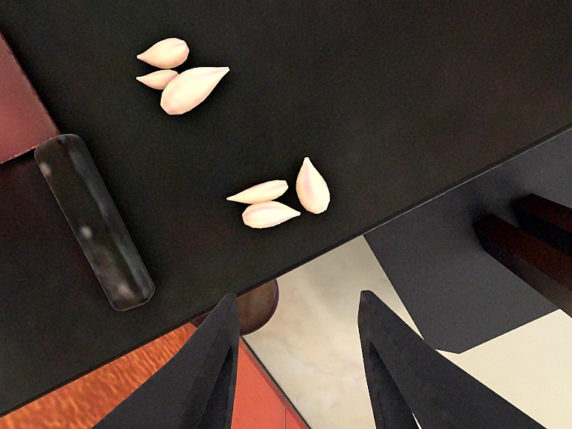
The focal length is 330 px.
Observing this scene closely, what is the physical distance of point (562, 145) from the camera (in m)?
0.72

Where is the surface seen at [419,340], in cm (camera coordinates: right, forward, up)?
(2.9, 7.3, -2.8)

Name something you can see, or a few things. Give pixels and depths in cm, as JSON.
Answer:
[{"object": "cleaver", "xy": [18, 133], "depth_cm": 19.1}, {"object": "garlic clove", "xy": [307, 194], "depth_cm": 19.5}]

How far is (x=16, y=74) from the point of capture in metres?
0.18

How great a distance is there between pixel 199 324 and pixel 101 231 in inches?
27.34

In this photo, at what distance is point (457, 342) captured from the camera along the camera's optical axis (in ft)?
2.94

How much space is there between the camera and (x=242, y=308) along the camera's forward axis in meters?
0.92

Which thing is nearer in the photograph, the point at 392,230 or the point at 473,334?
the point at 392,230

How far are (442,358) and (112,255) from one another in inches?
7.56

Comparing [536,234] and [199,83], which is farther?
[536,234]

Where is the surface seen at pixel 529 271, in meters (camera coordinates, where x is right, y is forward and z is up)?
(0.451, 0.620, -0.106)

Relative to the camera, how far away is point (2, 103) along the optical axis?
0.610ft

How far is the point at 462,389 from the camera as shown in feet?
0.19

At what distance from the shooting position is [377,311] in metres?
0.09

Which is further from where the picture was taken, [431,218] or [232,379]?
[431,218]

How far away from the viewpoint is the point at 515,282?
32.91 inches

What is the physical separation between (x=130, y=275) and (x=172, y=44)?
13.6 cm

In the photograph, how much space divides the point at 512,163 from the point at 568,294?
1.065ft
